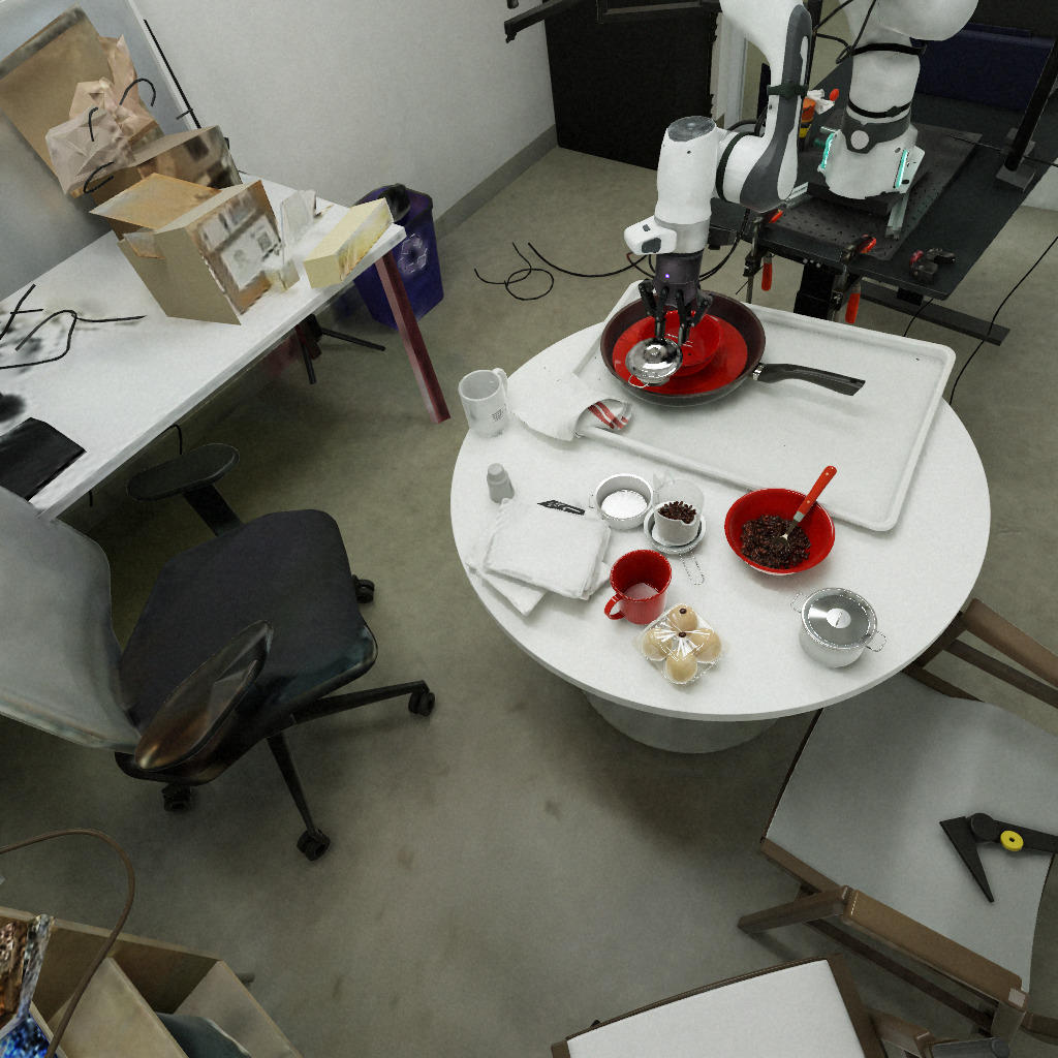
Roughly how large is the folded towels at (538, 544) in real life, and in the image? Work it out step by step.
Physical size ≈ 17.1 cm
Endpoints: (493, 531), (595, 561)
Apparent size = √((595 - 493)² + (561 - 531)²) = 106 px
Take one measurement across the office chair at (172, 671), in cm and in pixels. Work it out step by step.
Physical size ≈ 58.0 cm
Endpoints: (118, 765), (265, 514)
Apparent size = √((265 - 118)² + (765 - 514)²) = 291 px
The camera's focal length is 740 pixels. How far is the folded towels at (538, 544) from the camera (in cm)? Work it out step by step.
Depth = focal length · physical size / apparent size = 740 · 17.1 / 106 = 119.4 cm
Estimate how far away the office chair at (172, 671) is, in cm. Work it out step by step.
Depth = focal length · physical size / apparent size = 740 · 58.0 / 291 = 147.5 cm
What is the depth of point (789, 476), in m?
1.26
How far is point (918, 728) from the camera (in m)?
1.31
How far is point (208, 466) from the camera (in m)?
1.55
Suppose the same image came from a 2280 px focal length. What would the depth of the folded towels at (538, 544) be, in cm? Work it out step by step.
Depth = focal length · physical size / apparent size = 2280 · 17.1 / 106 = 367.8 cm
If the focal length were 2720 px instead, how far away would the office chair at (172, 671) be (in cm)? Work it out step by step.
Depth = focal length · physical size / apparent size = 2720 · 58.0 / 291 = 542.1 cm
